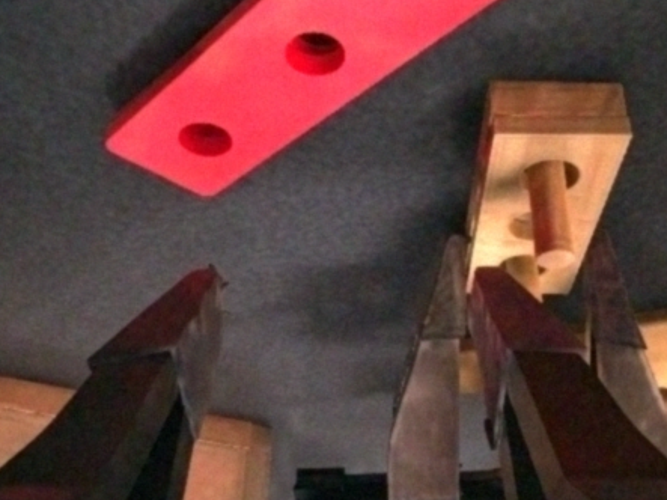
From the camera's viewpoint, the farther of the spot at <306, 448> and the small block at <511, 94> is the spot at <306, 448>.
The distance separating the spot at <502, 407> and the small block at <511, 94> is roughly 3in.
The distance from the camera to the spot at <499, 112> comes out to 7in.
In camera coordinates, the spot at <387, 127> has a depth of 8in.
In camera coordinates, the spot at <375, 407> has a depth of 14in.
